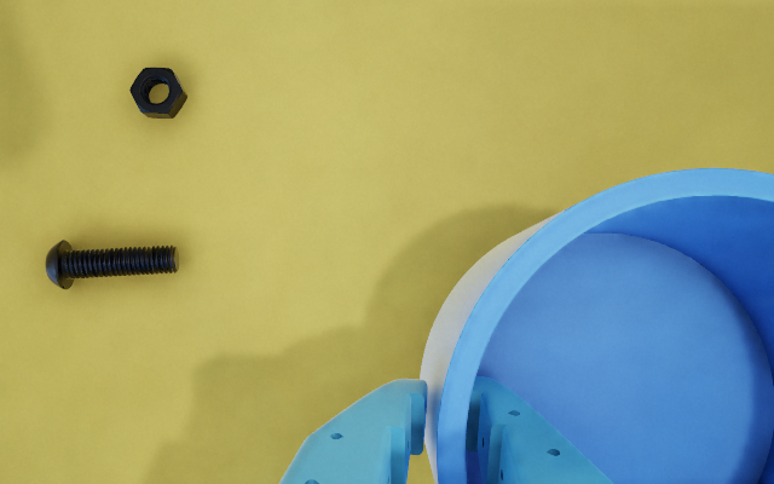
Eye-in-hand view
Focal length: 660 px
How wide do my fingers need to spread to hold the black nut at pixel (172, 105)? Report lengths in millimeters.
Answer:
Around 15 millimeters
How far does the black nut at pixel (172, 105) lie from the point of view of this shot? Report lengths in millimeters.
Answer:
Around 187 millimeters
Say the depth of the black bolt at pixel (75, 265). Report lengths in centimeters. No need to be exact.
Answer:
Around 18 centimeters
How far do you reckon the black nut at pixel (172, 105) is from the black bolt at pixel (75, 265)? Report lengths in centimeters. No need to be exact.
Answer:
Around 5 centimeters
